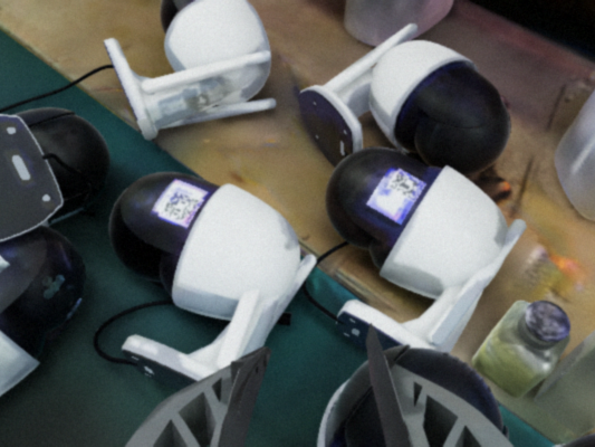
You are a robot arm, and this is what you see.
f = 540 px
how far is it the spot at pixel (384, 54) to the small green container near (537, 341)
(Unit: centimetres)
I'd say 31.7 centimetres.
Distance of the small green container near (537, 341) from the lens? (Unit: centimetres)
That's 38.5 centimetres.
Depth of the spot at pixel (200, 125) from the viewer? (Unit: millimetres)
It's about 598 millimetres away.
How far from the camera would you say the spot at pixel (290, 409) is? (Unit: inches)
The camera is 17.1 inches from the spot at pixel (290, 409).
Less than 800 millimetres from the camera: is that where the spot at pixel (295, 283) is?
yes
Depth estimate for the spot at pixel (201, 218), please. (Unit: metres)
Roughly 0.404 metres from the viewpoint.
